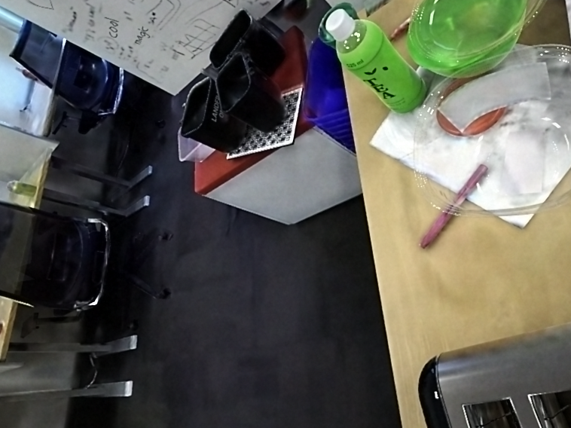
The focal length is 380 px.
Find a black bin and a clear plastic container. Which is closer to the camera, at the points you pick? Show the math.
Black bin: pixel (236, 84), depth ~ 115.9 cm
Clear plastic container: pixel (543, 136), depth ~ 47.0 cm
Depths: 47.0 < 115.9
Answer: clear plastic container
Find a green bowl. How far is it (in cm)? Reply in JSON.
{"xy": [489, 0], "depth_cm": 48.2}
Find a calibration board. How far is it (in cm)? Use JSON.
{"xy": [248, 148], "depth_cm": 118.9}
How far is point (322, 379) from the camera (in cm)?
145.2
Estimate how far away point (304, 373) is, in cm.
151.2
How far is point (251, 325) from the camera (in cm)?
178.2
